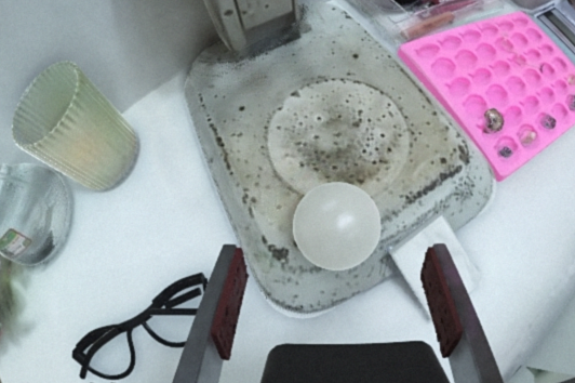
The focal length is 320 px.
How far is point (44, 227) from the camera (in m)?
0.181
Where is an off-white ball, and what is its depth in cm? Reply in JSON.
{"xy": [324, 234], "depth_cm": 14.8}
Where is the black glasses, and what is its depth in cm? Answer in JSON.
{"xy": [165, 320], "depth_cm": 18.7}
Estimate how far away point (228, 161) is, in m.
0.206
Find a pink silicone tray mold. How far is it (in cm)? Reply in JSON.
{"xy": [526, 100], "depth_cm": 23.5}
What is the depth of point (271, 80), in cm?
22.4
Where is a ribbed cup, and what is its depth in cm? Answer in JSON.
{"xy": [61, 114], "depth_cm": 18.3}
